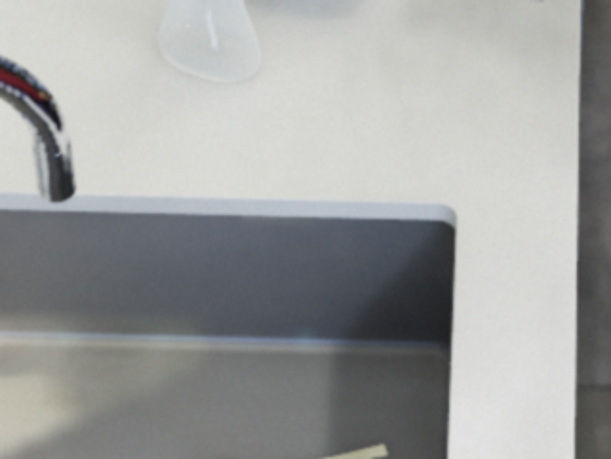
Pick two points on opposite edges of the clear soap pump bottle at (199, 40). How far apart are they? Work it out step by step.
True size: about 7.7 cm
Edges: (158, 40), (256, 40)
Size in the image = 256 - 158 = 98 px
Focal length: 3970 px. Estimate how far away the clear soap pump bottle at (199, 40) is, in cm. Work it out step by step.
Depth = focal length * true size / size in the image = 3970 * 7.7 / 98 = 311.9 cm
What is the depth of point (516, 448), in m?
2.77
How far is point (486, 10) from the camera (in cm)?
304.4
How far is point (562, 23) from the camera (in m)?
3.03
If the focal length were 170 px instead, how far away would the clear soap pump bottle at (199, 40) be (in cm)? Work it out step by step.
Depth = focal length * true size / size in the image = 170 * 7.7 / 98 = 13.4 cm
